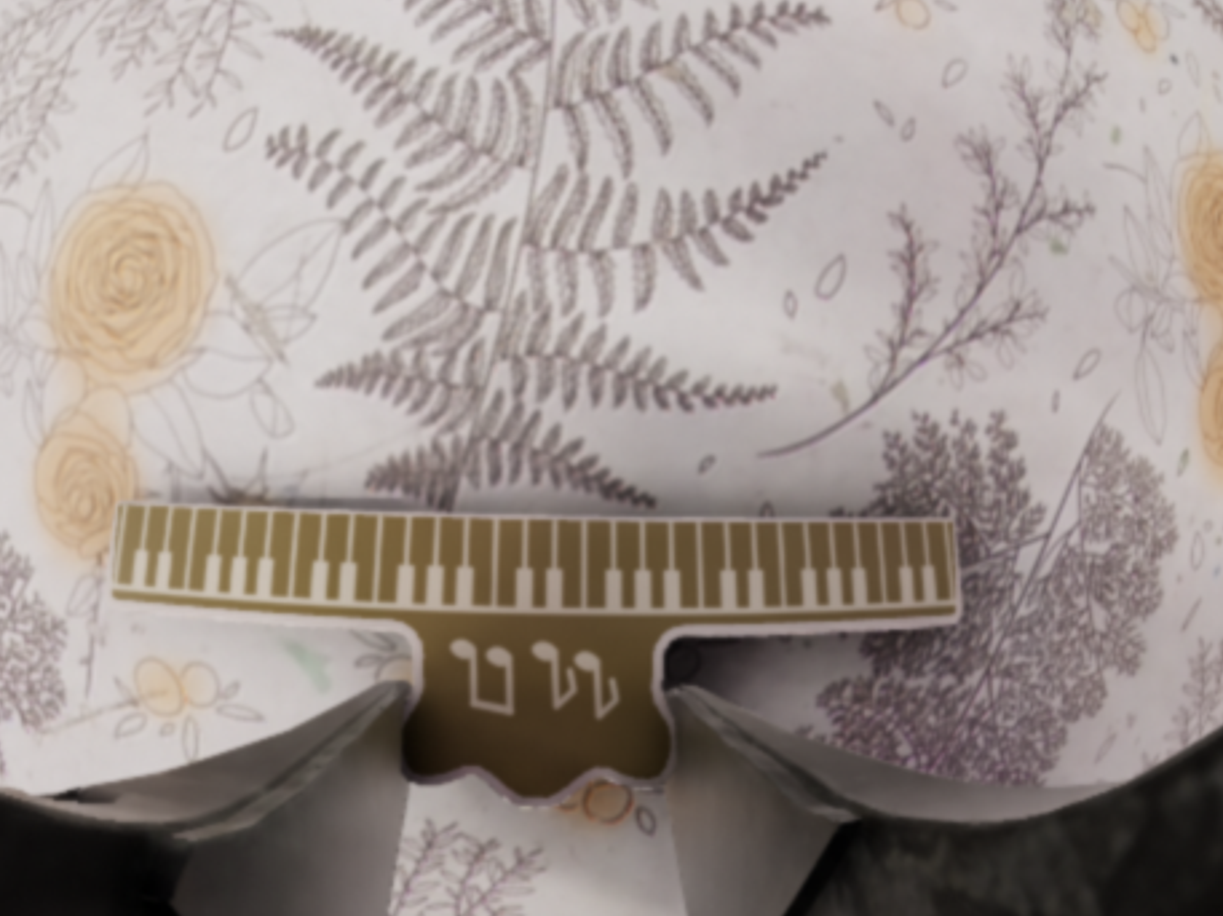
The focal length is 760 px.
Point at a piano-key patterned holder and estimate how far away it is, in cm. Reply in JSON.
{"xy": [528, 598], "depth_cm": 11.6}
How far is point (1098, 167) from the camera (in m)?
0.117
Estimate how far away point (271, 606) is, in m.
0.115
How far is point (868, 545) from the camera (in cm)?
11.9
